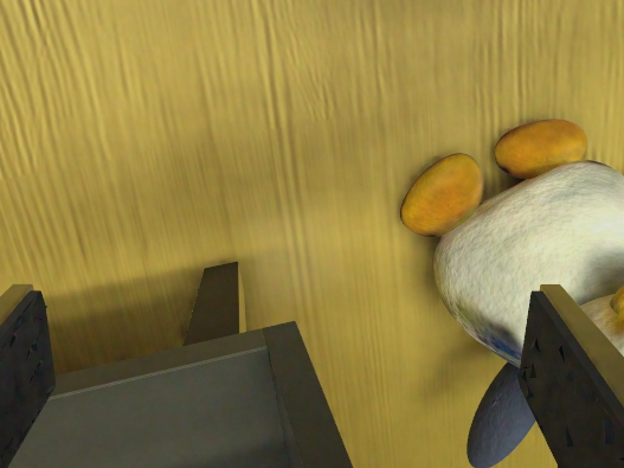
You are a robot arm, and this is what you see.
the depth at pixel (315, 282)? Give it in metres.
0.441 metres.

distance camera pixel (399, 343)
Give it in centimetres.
47.3 centimetres.

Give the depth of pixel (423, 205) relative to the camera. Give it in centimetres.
41.3 centimetres.

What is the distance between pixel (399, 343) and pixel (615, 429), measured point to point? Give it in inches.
14.8 inches.

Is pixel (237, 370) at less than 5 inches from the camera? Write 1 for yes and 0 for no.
0

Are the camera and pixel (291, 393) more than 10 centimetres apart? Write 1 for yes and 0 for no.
1

